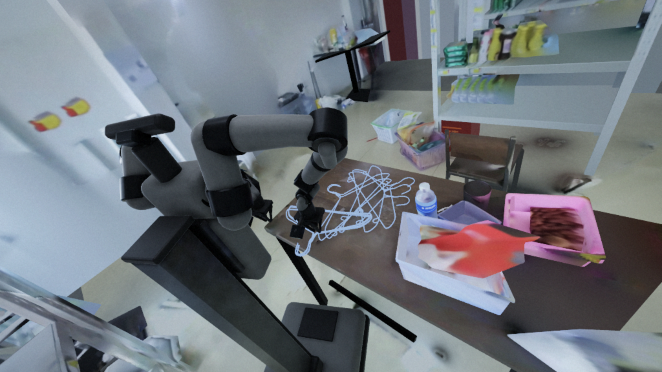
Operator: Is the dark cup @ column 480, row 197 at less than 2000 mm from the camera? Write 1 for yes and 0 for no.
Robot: 1
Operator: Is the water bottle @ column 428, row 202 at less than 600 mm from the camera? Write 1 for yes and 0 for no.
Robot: 0
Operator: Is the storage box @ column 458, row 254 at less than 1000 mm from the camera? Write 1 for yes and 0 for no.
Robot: 1
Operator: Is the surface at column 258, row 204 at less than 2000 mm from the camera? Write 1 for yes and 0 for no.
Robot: 1
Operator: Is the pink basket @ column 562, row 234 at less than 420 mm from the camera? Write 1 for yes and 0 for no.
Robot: 0
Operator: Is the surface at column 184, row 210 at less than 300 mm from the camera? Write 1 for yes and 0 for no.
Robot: 0
